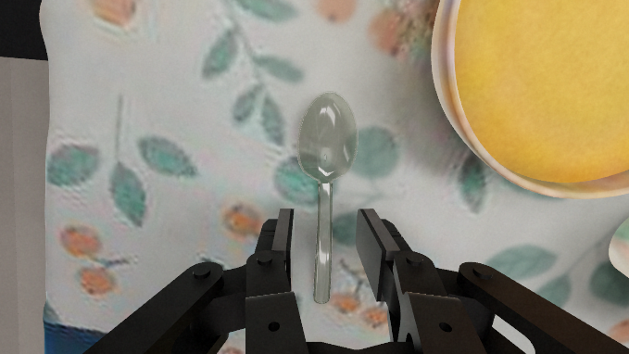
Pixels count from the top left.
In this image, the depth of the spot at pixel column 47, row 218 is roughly 15.1 cm.
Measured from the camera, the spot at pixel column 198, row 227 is 15.8 cm away.
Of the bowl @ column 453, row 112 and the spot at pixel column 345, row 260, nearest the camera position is the bowl @ column 453, row 112.
